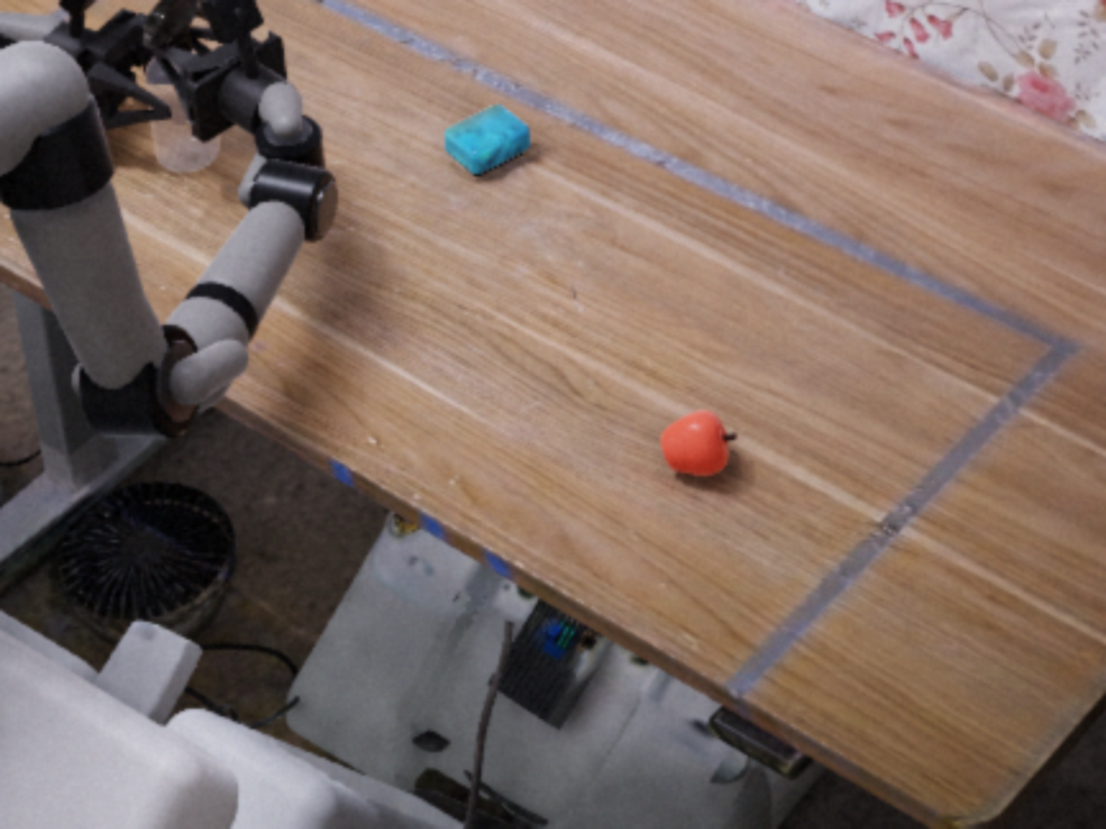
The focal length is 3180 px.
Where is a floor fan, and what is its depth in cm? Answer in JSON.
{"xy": [154, 571], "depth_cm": 362.4}
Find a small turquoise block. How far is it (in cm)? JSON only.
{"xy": [477, 139], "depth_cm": 291.0}
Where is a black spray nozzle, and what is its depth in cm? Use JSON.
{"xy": [177, 14], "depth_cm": 283.7}
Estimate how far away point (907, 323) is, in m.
2.760
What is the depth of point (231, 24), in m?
2.743
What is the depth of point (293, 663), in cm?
362.2
